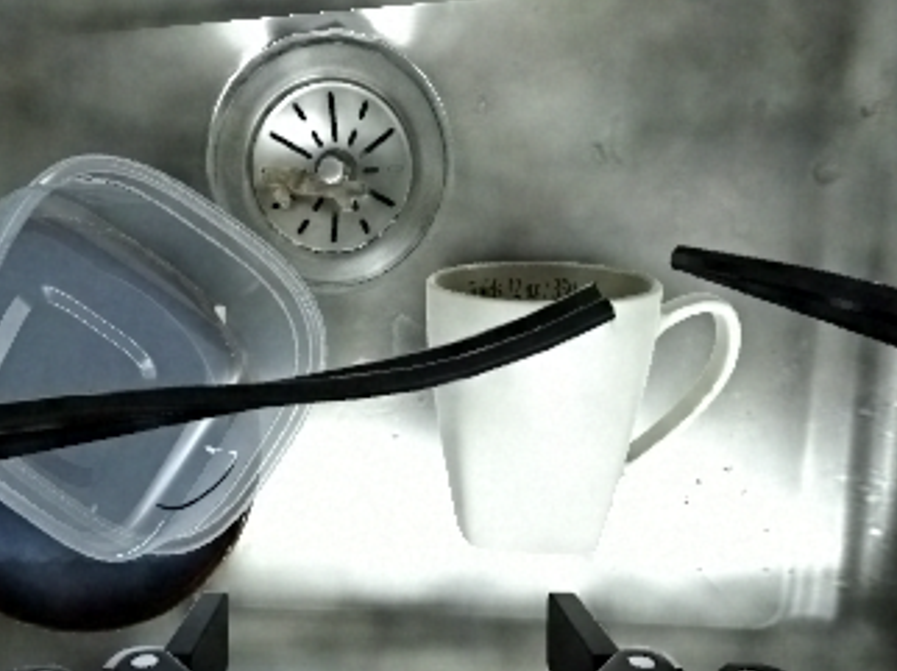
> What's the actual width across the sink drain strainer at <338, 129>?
I'd put it at 82 mm.
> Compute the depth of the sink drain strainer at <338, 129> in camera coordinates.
It's roughly 328 mm from the lens.
